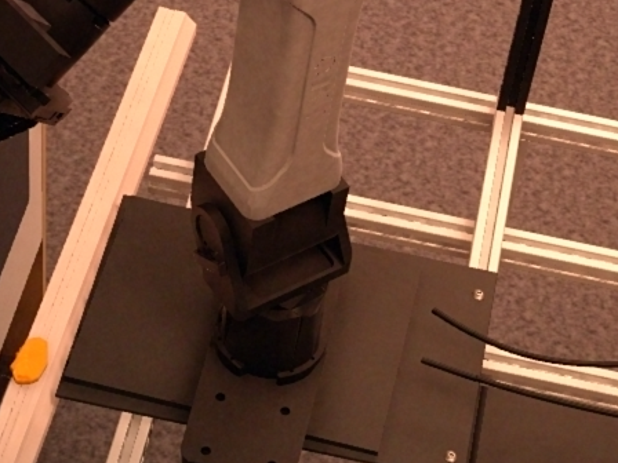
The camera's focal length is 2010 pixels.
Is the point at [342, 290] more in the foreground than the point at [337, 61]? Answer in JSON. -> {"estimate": false}
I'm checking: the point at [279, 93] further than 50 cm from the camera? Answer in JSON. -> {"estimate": true}
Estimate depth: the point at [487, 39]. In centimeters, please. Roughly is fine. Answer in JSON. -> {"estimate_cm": 242}
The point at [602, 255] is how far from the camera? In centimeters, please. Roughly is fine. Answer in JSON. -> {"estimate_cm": 139}
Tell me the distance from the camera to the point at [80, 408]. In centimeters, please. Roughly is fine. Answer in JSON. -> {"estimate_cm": 201}
